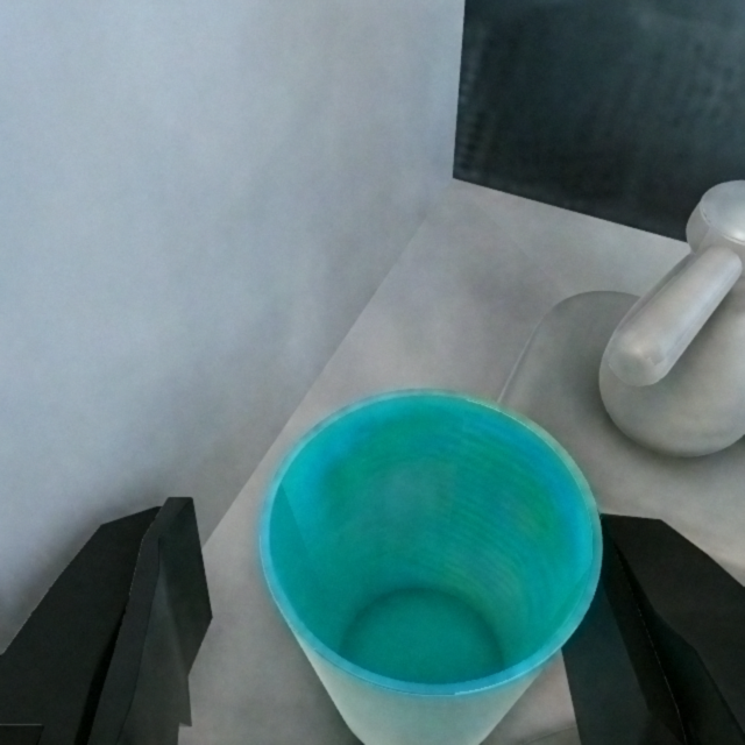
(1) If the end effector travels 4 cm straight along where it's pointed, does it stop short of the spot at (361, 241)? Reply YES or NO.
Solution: YES
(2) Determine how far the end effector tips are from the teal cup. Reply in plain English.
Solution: Something like 1.4 cm.
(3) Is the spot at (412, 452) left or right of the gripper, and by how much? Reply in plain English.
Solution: It comes to 0.4 cm right.
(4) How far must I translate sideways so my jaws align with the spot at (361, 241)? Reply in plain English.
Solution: Should be 0.4 cm left.
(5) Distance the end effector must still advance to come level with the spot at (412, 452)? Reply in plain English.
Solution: About 0.8 cm, forward only.
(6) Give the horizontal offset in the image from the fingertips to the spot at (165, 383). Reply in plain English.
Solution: I'd say 3.2 cm left.
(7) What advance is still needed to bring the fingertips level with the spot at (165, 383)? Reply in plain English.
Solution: The spot at (165, 383) is 1.6 cm ahead.
